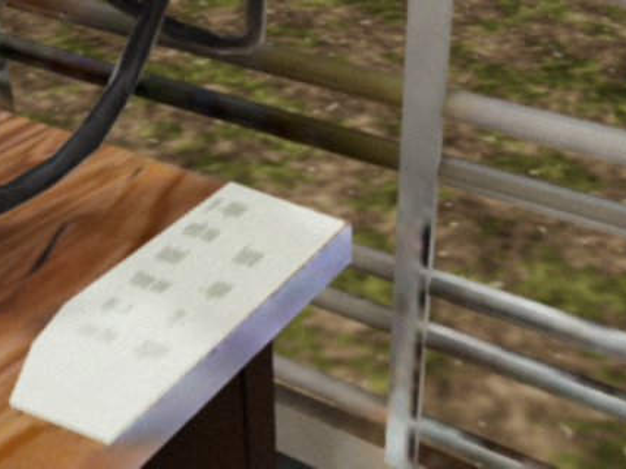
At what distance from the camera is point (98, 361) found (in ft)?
0.891

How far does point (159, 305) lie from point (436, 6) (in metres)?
0.152

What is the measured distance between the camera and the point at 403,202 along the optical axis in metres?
0.403

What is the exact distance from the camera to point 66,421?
0.252 m

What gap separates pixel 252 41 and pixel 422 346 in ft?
0.795

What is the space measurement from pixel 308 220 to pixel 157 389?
9.5cm

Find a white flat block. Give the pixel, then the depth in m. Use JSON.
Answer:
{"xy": [210, 245], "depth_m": 0.321}

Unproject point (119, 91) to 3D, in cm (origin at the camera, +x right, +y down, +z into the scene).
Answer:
(-3.9, -2.9, 19.5)

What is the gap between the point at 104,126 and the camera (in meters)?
0.196

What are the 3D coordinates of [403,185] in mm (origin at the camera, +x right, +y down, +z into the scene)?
(38, -20, 399)

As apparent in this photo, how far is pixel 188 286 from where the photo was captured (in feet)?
0.989

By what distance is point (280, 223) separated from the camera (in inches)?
13.08

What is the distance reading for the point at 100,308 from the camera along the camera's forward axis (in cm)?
29.2

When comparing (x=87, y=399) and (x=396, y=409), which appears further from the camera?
(x=396, y=409)

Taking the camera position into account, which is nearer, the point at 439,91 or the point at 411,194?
the point at 439,91

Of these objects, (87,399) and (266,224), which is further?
(266,224)

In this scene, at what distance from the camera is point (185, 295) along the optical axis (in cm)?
29.8
